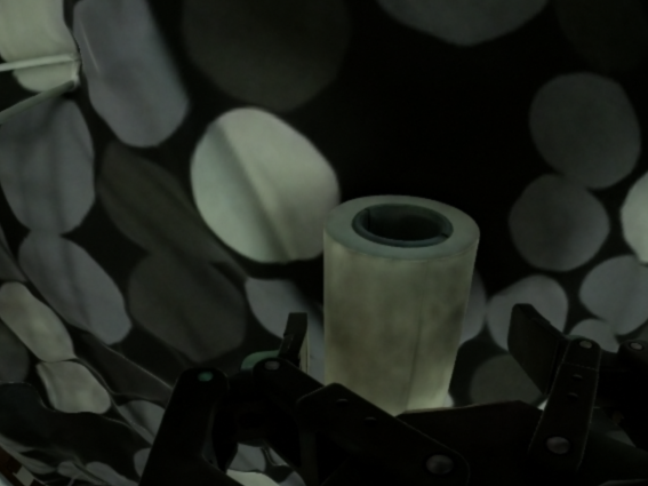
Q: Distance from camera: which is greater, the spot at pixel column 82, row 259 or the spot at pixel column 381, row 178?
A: The spot at pixel column 82, row 259.
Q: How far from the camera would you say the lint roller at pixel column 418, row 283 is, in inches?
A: 5in.
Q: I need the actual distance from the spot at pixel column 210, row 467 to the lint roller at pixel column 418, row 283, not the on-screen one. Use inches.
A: 3in.
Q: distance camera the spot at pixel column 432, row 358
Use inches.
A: 6in.
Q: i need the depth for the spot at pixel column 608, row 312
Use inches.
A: 7in.
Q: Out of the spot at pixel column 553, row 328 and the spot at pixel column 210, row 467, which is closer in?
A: The spot at pixel column 210, row 467.
